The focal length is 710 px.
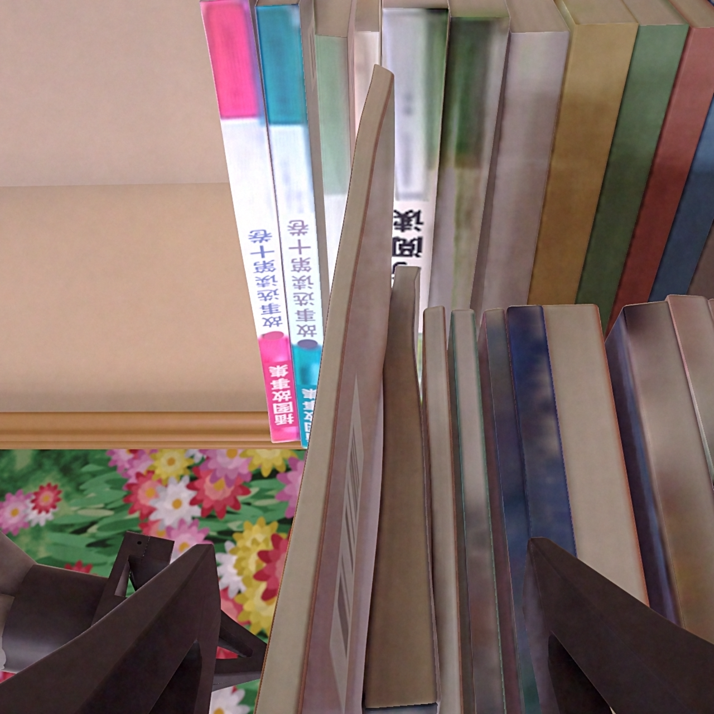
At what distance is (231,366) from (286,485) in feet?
0.682

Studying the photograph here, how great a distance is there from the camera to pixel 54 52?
1.017 metres

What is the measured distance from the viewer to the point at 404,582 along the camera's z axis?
5.85 inches

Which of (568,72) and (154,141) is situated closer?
(568,72)

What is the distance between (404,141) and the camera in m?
0.274

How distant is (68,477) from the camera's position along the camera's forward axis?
0.947m

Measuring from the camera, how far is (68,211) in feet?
3.970

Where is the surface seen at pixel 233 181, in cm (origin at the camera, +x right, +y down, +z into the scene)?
(-5.1, -7.2, 29.1)

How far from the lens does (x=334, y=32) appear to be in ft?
0.839

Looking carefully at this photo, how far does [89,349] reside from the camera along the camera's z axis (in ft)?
3.480

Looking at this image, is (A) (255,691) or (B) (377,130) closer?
(B) (377,130)

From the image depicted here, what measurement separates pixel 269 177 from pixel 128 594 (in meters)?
0.720

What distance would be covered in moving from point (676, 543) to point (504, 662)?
5.3cm

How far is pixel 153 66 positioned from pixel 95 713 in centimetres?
110.7

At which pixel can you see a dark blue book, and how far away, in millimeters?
[559,523], 173 millimeters

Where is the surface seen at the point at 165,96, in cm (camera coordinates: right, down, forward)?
(-29.2, -39.8, 107.9)

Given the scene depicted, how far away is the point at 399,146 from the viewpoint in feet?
0.904
